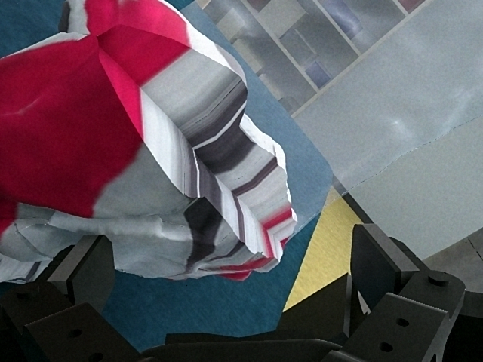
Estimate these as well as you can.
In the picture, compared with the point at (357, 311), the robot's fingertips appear higher.
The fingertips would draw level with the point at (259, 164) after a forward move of 0.9 inches.
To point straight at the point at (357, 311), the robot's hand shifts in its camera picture down.
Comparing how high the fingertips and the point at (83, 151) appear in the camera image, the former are lower.
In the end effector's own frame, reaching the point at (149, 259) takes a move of 1.4 inches to the left, 0.7 inches down and 0.9 inches forward.
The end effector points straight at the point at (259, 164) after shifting 0.5 inches to the right and 1.0 inches up.
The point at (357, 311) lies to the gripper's right.
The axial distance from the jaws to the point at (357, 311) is 11.2 inches.
